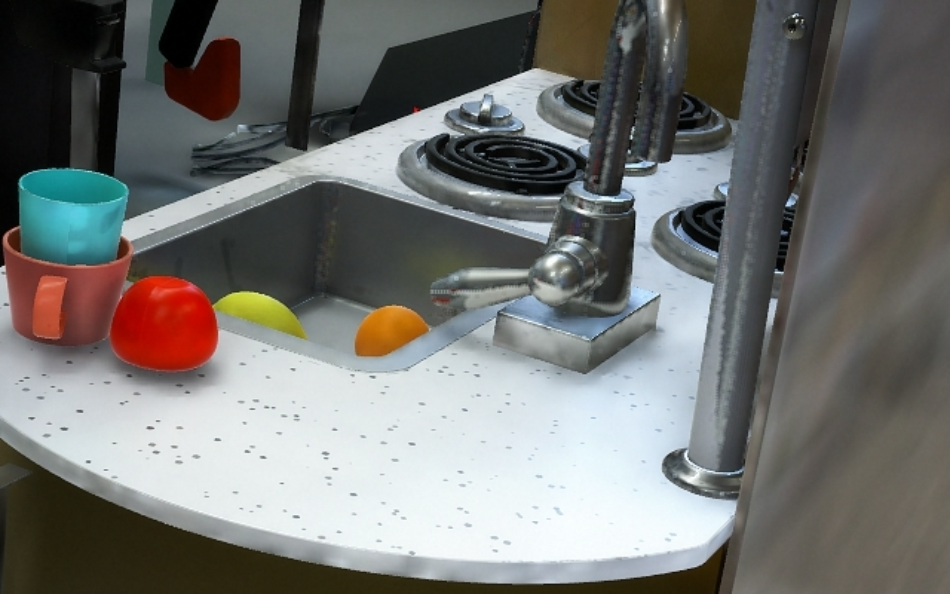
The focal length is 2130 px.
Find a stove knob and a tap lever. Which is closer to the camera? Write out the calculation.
Stove knob: pixel (492, 118), depth ≈ 138.0 cm
Tap lever: pixel (549, 271), depth ≈ 99.8 cm
Compare the depths: 99.8 < 138.0
Closer: tap lever
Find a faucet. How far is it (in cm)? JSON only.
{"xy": [659, 45], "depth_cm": 92.9}
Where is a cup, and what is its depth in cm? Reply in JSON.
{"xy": [64, 299], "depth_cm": 94.4}
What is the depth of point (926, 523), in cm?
130.4
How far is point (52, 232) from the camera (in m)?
0.94
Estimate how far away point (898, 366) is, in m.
1.09
